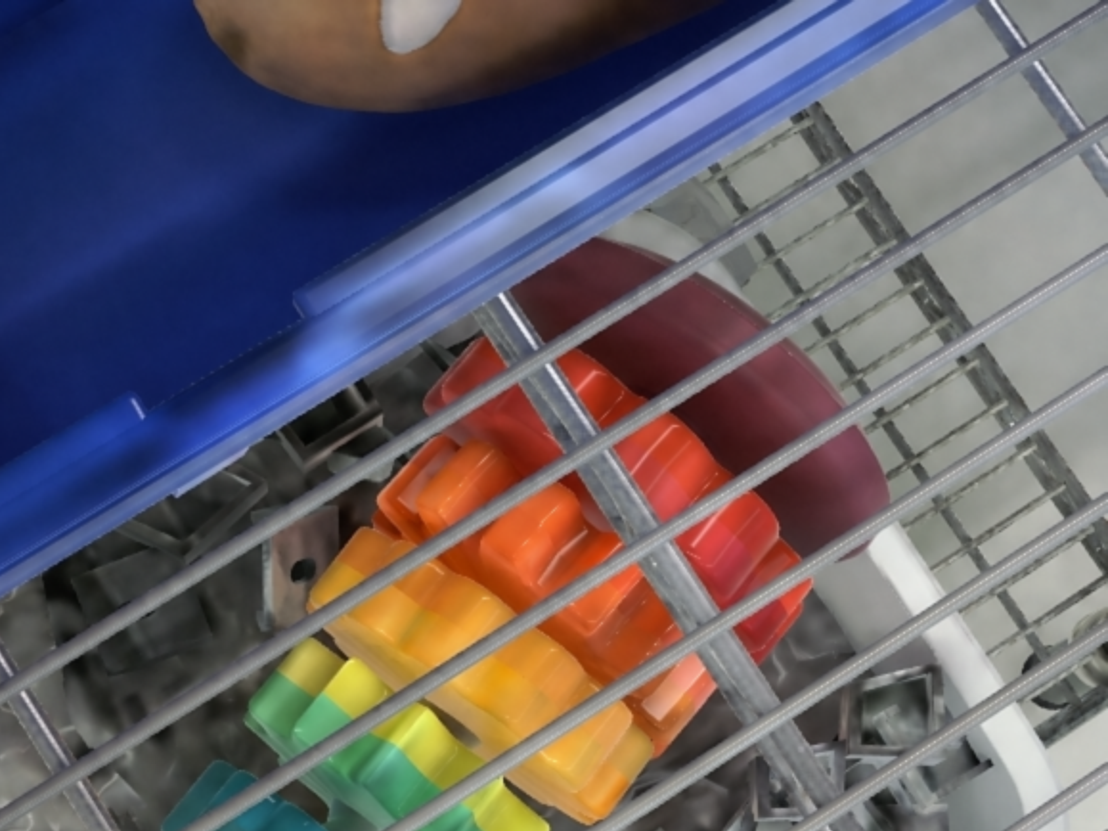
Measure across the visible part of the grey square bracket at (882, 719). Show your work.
Actual size ≈ 3.7 cm
Opposite edges: (838, 730), (943, 704)
Size in the image = √((943 − 838)² + (730 − 704)²) = 108 px
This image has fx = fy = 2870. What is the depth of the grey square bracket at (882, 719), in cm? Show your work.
Distance = focal length × actual size ÷ size in the image = 2870 × 3.7 ÷ 108 = 98.3 cm
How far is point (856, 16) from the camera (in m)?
0.414
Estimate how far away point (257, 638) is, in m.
0.998
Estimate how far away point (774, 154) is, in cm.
130.1
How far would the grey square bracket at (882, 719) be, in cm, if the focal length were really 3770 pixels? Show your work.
Distance = focal length × actual size ÷ size in the image = 3770 × 3.7 ÷ 108 = 129.2 cm
